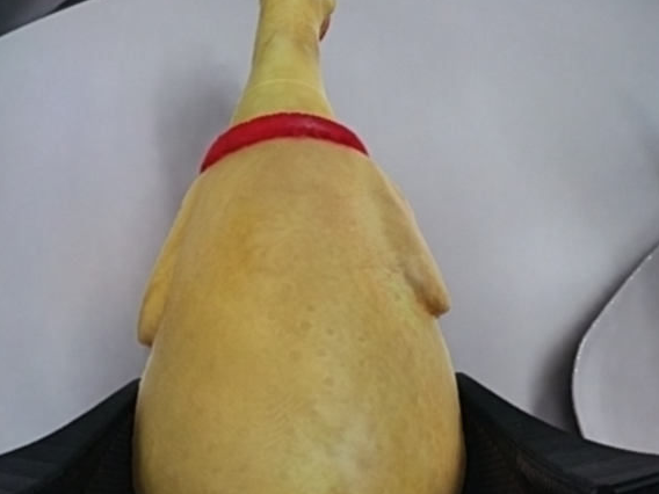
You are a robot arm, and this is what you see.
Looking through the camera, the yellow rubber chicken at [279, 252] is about 4 inches away.
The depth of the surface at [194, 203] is 5 inches.
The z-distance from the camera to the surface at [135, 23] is 12 inches.
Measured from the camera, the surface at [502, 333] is 9 inches away.
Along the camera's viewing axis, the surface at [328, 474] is 3 inches out.
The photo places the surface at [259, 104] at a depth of 5 inches.
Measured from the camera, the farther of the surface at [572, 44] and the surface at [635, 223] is the surface at [572, 44].
